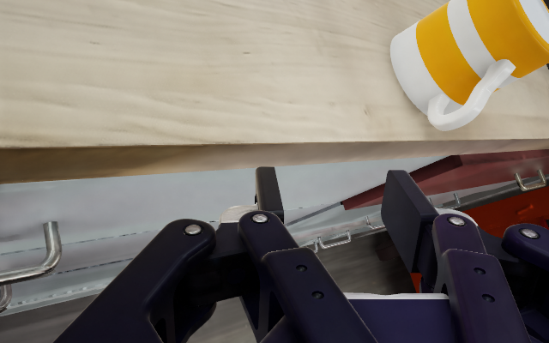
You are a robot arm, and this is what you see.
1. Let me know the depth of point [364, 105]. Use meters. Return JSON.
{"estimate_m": 0.272}
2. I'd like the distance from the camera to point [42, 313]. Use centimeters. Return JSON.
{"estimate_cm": 88.5}
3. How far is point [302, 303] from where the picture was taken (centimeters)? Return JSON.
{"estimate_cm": 8.6}
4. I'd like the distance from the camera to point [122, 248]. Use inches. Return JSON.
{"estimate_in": 15.9}
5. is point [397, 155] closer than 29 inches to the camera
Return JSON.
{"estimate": true}
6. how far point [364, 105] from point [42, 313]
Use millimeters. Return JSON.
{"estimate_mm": 866}
